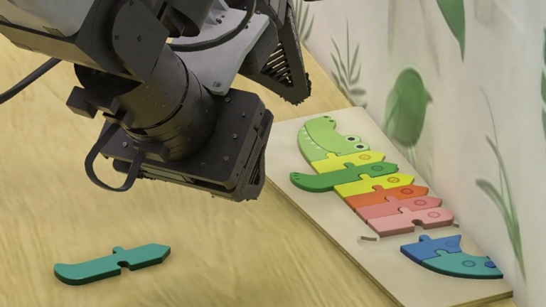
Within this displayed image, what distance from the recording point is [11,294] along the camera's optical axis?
1.34 metres

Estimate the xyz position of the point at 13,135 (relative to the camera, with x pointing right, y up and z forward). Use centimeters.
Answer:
(-21.6, 1.5, 157.5)

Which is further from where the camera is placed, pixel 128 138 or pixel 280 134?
pixel 280 134

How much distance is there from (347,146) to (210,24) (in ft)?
0.98

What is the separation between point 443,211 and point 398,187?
0.05 metres

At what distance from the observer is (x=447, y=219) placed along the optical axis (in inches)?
56.33

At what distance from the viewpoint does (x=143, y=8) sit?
1105 millimetres

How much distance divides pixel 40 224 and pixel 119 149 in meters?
0.20

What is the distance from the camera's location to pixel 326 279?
1364 millimetres

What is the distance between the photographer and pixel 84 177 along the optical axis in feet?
4.94

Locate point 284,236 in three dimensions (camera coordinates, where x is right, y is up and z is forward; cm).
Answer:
(0.8, -6.2, 142.3)

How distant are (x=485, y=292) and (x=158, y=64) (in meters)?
0.33

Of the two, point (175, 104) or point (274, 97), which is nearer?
point (175, 104)

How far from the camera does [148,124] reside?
46.76 inches

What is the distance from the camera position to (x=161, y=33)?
3.699ft

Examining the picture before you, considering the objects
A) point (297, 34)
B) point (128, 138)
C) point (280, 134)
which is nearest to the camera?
point (128, 138)

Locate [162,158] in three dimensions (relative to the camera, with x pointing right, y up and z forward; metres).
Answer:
(-0.071, -0.003, 1.214)

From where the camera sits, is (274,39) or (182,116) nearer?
(182,116)

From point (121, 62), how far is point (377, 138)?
493mm

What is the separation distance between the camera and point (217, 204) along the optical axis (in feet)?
4.82

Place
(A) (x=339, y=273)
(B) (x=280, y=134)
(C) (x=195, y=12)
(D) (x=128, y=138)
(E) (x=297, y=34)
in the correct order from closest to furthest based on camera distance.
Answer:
1. (C) (x=195, y=12)
2. (D) (x=128, y=138)
3. (A) (x=339, y=273)
4. (E) (x=297, y=34)
5. (B) (x=280, y=134)

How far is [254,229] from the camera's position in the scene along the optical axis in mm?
1431

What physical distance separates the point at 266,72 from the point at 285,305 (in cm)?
22.2
